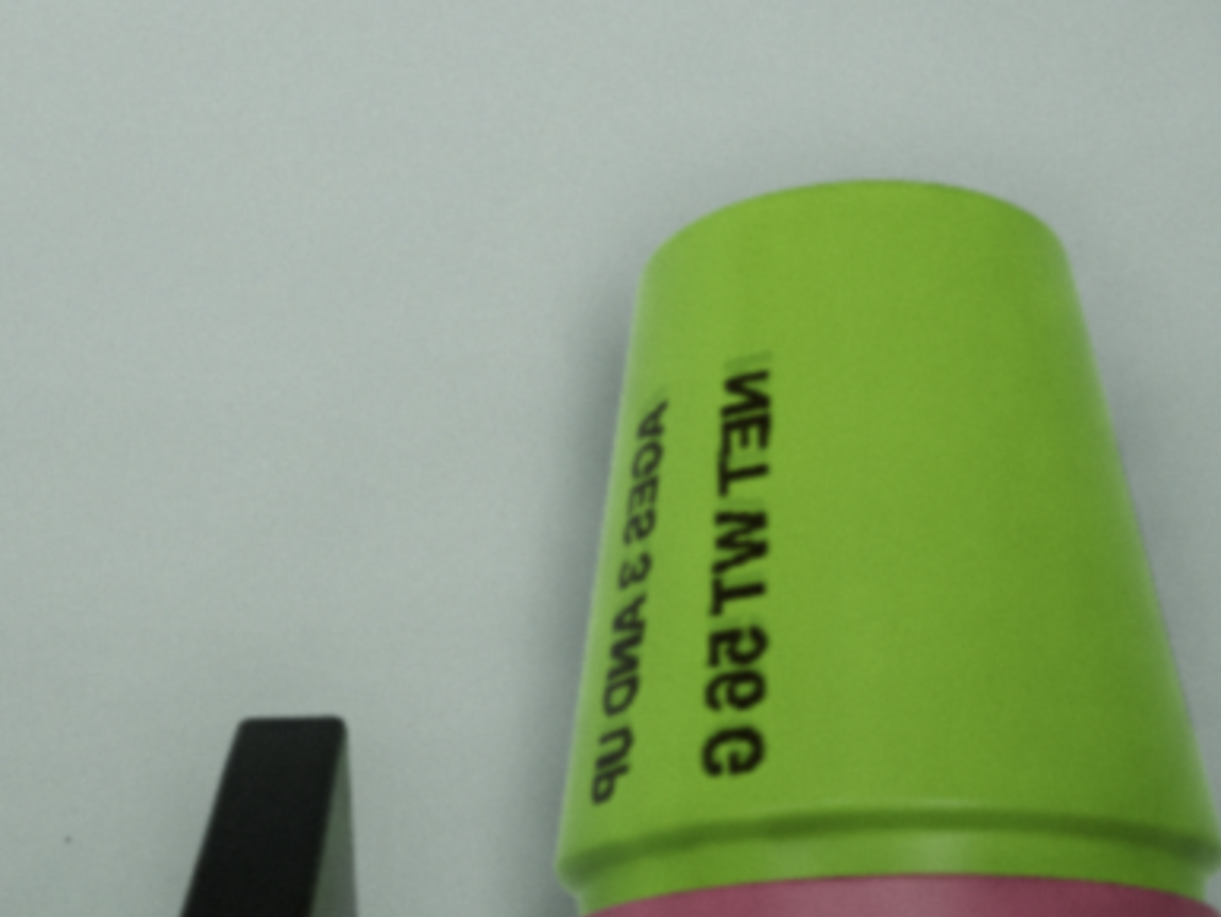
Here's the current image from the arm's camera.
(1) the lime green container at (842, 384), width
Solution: 3.9 cm.
